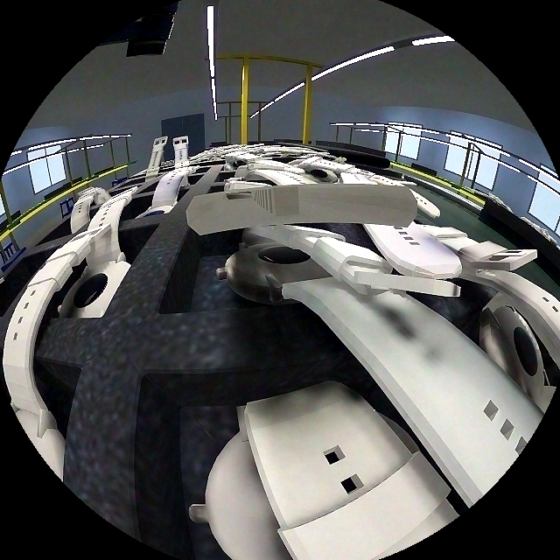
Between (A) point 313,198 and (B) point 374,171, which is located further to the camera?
(B) point 374,171

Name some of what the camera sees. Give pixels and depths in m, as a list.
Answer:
- white smartwatch (395, 206): 0.018 m
- black tray (495, 209): 0.247 m

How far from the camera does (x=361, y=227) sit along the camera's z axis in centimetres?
10.7

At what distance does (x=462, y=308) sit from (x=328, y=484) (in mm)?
63

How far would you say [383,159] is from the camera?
0.589 metres

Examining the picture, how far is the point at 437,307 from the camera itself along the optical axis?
1.86 inches

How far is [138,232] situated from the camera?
0.084m

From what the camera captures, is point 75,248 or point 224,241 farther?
point 224,241

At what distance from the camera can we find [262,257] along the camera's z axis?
0.072 m

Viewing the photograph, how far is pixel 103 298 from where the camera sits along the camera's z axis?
5.7cm

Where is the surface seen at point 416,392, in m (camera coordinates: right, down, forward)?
(0.017, 0.014, 0.018)

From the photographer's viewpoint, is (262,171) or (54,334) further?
(262,171)

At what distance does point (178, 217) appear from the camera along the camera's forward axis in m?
0.090

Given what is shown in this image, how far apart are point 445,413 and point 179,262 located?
0.253 feet

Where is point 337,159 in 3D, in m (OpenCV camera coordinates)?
(0.070, -0.148, 0.215)

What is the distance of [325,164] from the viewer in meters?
0.186

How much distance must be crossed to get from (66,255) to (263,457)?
3.60 inches

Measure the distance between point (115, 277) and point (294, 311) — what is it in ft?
0.242
